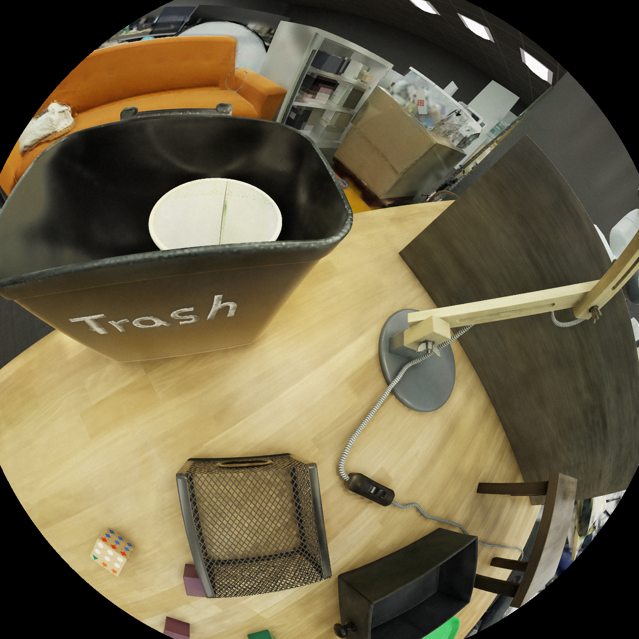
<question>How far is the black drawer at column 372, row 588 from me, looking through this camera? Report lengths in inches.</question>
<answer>4.9</answer>
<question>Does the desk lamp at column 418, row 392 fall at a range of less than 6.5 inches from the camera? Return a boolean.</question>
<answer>False</answer>
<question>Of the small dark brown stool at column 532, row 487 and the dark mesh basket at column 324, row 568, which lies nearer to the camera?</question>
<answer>dark mesh basket</answer>
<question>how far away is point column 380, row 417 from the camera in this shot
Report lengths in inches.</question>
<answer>10.1</answer>
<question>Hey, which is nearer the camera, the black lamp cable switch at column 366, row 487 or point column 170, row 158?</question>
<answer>point column 170, row 158</answer>
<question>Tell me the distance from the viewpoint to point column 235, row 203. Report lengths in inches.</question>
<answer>6.7</answer>
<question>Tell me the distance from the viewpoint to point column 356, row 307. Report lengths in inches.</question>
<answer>12.0</answer>
